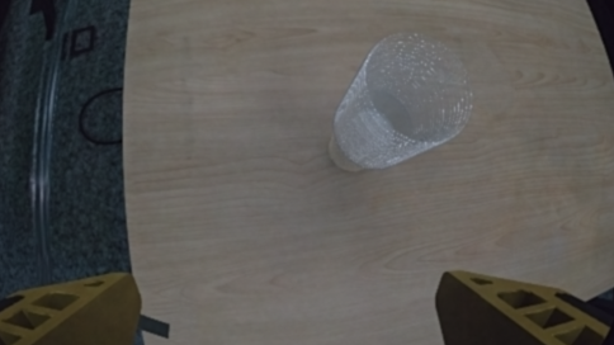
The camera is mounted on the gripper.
How far forward along the tool axis does the spot at [539, 221] sit relative to the gripper's fingertips? Reply in plain English.
Roughly 23.0 cm ahead of the tips.
What is the lateral distance, with direction, from the gripper tips to the spot at [539, 221]? Reply in plain English.
33.4 cm right, more or less.
